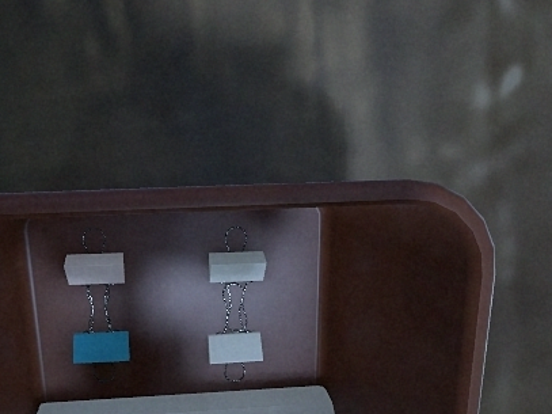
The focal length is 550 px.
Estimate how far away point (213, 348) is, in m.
0.207
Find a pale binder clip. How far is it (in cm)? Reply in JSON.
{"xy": [98, 272], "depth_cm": 19.4}
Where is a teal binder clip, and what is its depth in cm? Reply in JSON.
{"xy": [86, 349], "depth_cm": 20.2}
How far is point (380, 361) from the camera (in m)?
0.169
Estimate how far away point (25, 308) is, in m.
0.199
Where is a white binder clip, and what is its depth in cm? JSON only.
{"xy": [250, 266], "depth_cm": 19.7}
